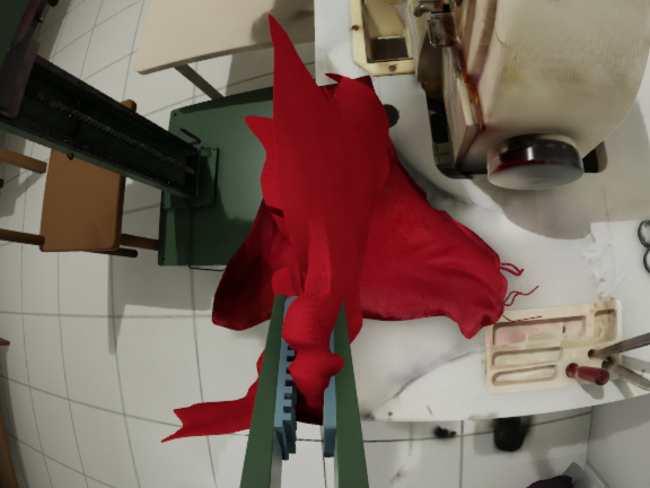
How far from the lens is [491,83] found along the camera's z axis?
0.612 ft

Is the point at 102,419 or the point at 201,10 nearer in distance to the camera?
the point at 201,10

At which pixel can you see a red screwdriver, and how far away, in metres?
(594, 377), 0.212 metres

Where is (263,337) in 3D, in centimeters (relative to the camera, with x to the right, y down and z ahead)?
(-20.4, 31.0, 116.4)

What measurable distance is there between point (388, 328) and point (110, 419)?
1620 mm

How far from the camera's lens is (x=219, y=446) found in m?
1.166

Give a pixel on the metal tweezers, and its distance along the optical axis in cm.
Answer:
(622, 347), 21.9 cm

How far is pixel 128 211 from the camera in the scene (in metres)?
1.384

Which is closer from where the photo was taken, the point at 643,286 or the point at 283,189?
the point at 283,189

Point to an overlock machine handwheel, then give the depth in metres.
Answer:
(528, 164), 0.218 metres

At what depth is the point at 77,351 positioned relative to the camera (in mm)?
1408

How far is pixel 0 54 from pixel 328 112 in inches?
12.37

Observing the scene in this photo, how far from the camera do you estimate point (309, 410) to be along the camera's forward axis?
3.72 inches

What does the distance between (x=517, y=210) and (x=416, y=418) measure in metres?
0.211

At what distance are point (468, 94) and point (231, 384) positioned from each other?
120.3 centimetres

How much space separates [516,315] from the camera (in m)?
0.286

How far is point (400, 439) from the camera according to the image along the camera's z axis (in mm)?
1011

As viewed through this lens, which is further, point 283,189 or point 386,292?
point 386,292

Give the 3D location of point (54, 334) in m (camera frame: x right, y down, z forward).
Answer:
(-1.397, 0.483, 1.468)

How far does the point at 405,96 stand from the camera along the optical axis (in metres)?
0.335
